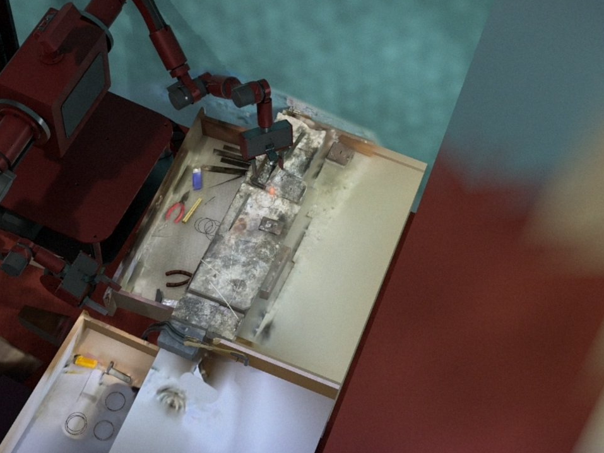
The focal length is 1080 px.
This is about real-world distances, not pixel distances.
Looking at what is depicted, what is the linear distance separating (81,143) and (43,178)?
6.82 inches

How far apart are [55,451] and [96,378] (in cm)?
24.7

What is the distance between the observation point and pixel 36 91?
3010 mm

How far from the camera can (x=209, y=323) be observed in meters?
3.24

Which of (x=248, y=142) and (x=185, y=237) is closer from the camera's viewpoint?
(x=248, y=142)

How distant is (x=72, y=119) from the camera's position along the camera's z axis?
10.413 ft

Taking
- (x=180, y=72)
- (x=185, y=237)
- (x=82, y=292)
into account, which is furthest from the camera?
(x=185, y=237)

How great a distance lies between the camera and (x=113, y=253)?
11.644ft

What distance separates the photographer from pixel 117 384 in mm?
3267

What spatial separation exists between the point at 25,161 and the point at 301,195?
0.89 metres

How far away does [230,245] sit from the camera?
334.6 centimetres

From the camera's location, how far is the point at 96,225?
3.39 m

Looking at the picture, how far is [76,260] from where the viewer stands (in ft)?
10.46

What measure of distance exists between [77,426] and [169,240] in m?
0.70

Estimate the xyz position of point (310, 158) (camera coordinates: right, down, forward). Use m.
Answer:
(0.027, -0.224, 3.532)

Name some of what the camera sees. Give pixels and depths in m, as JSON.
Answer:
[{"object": "bench drawer", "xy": [143, 276], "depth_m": 3.508}, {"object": "brown brick", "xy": [341, 155], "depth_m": 3.609}, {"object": "grey firebricks", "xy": [296, 163], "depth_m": 3.518}]

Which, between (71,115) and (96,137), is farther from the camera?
(96,137)

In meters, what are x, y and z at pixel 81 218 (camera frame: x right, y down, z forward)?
(-0.694, -0.025, 3.398)
